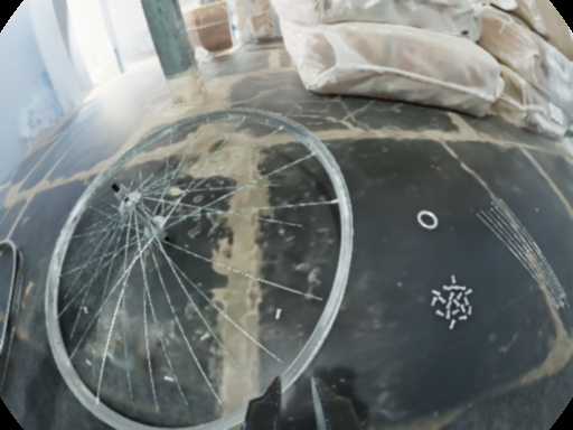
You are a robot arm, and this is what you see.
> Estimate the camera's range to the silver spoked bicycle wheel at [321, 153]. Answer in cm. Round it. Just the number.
33
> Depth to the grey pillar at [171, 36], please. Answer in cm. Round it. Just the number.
58
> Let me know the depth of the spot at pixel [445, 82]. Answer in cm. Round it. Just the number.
56
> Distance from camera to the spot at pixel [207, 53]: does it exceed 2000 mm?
No
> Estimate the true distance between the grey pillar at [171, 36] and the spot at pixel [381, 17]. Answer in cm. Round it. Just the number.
70
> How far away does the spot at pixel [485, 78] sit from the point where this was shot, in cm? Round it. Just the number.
49
